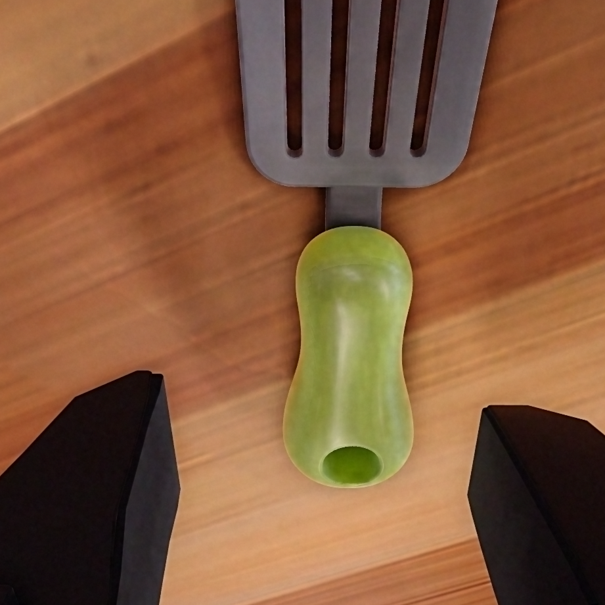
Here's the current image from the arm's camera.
Q: Is the surface at (572, 497) nearer to the camera than the surface at (399, 157), or the other way round?
a. the surface at (399, 157) b. the surface at (572, 497)
A: b
Q: Check whether the distance from the camera to the spatula seen at (361, 383) exceeds 4 centimeters.
a. Yes b. No
A: a
Q: Depth of the surface at (108, 470) from the viewer?
a. 3.4 centimeters b. 6.7 centimeters c. 26.6 centimeters d. 13.3 centimeters
A: b
Q: Compute the depth of the surface at (34, 519) in camera coordinates.
a. 6.1 centimeters b. 12.1 centimeters c. 24.2 centimeters
A: a
Q: Seen from the camera, which is farther off, the surface at (391, 462) or the surface at (96, 456)?
a. the surface at (391, 462) b. the surface at (96, 456)
A: a
Q: the camera and the surface at (308, 36) more than 10 centimeters apart?
a. No b. Yes
A: a
Q: Taking depth into account, what's the distance between the spatula seen at (361, 383) and the surface at (108, 470)?
a. 1.9 centimeters b. 8.3 centimeters c. 17.2 centimeters d. 4.0 centimeters
A: d
